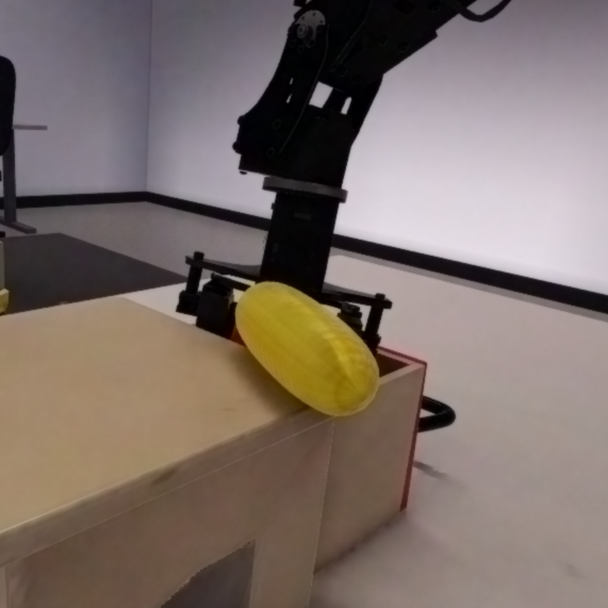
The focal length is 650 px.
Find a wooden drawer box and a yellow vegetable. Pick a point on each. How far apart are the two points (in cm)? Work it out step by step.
Wooden drawer box: pixel (70, 480), depth ≈ 17.7 cm
Yellow vegetable: pixel (315, 335), depth ≈ 21.7 cm
Gap across the image ≈ 8.2 cm
Depth gap = 21.7 - 17.7 = 4.0 cm
Total distance = √(gap across the image² + depth gap²) = √(8.2² + 4.0²) = 9.1 cm
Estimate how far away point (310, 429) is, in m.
0.24
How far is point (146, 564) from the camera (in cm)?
19.6
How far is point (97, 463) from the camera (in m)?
0.19
